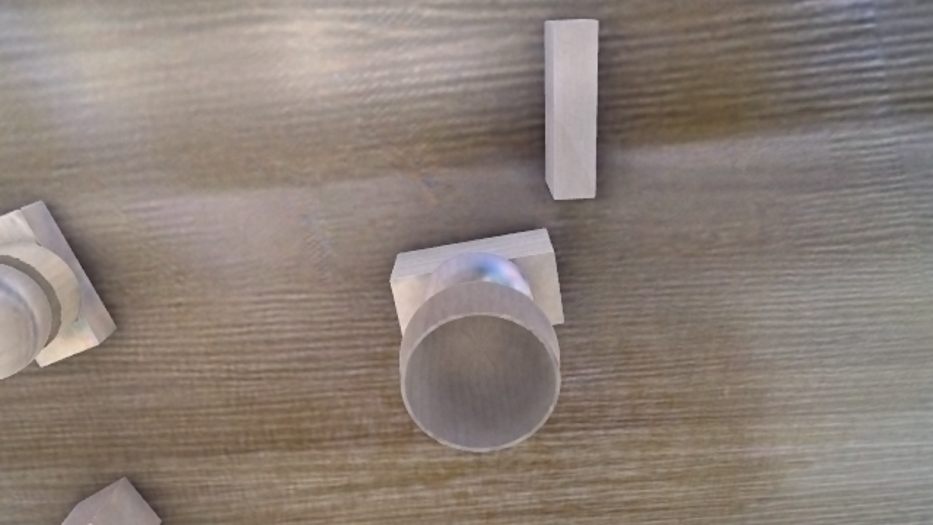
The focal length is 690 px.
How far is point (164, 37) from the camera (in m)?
0.256
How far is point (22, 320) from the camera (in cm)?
23.8
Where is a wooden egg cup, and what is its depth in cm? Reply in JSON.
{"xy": [458, 394], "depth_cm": 22.7}
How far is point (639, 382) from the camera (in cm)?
30.5
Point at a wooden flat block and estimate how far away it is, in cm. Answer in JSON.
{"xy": [580, 92], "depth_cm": 23.4}
